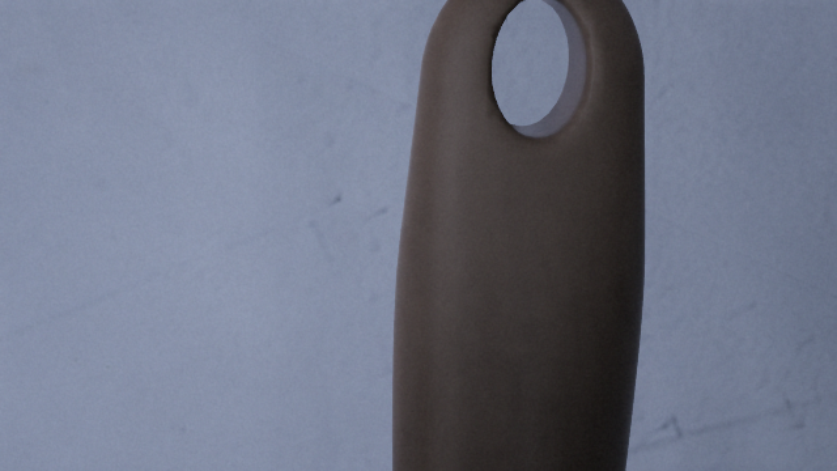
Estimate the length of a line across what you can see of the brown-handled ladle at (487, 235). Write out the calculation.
Actual span ≈ 2.3 cm
Edges: (400, 235), (644, 235)
Apparent span = 644 - 400 = 244 px
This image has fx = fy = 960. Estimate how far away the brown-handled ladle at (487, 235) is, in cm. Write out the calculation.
Depth = focal length × actual span / apparent span = 960 × 2.3 / 244 = 9.0 cm
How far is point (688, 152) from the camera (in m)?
0.193
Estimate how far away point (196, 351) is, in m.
0.232
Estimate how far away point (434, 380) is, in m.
0.089
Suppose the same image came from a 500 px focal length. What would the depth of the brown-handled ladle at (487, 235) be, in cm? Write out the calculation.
Depth = focal length × actual span / apparent span = 500 × 2.3 / 244 = 4.7 cm
